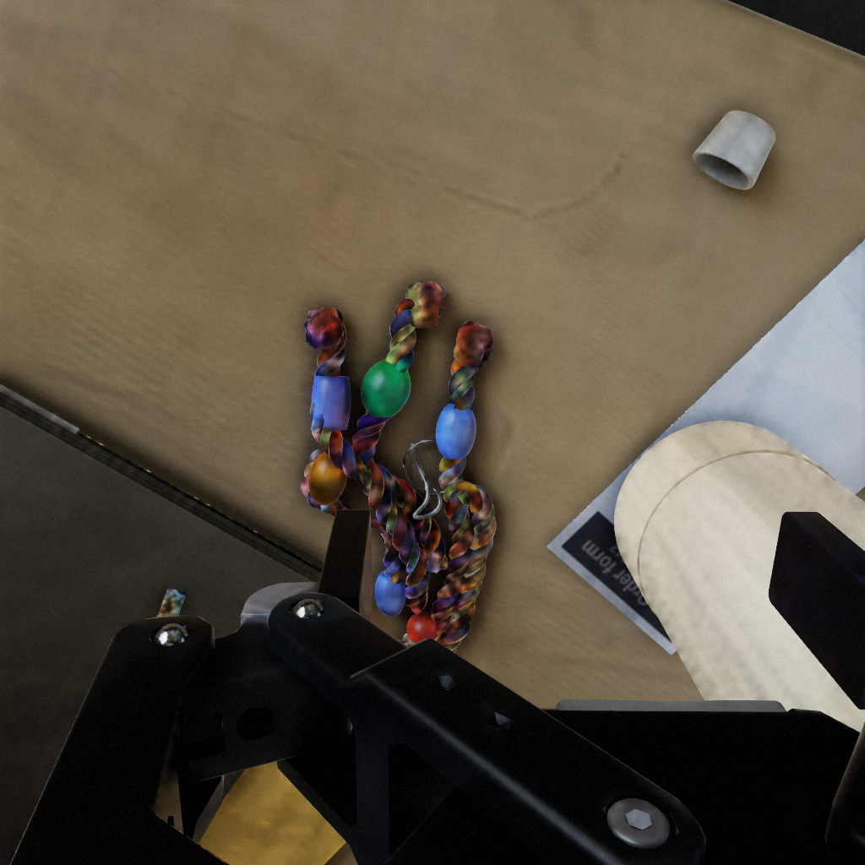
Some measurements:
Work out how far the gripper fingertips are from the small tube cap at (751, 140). 199 mm
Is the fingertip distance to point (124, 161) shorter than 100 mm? no
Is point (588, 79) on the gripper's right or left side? right
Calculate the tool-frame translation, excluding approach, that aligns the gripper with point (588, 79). 36 mm right, 113 mm up
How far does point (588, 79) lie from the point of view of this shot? 304 mm
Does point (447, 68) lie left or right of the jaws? left
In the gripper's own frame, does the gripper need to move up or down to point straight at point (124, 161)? up
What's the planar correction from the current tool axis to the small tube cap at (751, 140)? 95 mm right, 89 mm up
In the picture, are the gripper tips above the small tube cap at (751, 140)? no
